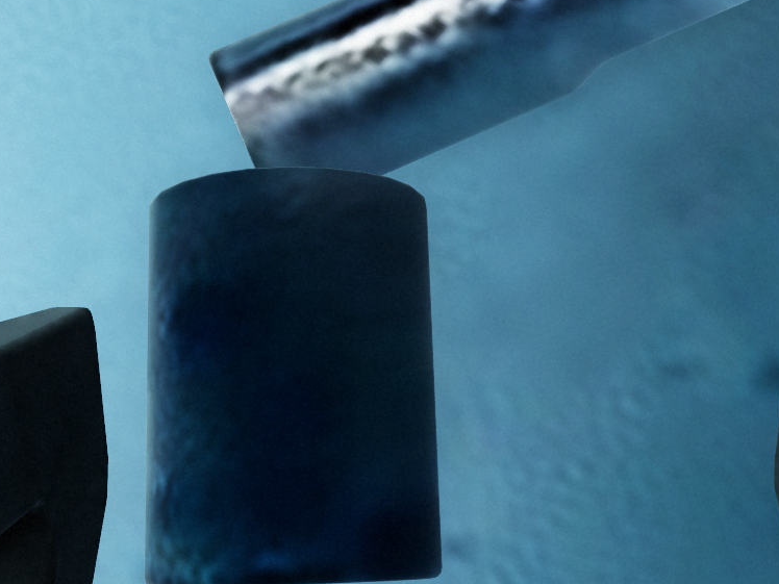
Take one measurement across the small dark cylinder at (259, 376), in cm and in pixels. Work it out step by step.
True size: about 2.3 cm
Edges: (146, 380), (434, 370)
Apparent size = sqrt((434 - 146)^2 + (380 - 370)^2) = 288 px
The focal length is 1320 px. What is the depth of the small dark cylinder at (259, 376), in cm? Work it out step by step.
Depth = focal length * true size / apparent size = 1320 * 2.3 / 288 = 10.5 cm
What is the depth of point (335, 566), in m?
0.096
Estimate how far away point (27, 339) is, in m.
0.072
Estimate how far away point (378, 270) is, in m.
0.104
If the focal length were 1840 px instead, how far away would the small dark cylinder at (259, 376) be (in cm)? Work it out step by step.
Depth = focal length * true size / apparent size = 1840 * 2.3 / 288 = 14.7 cm
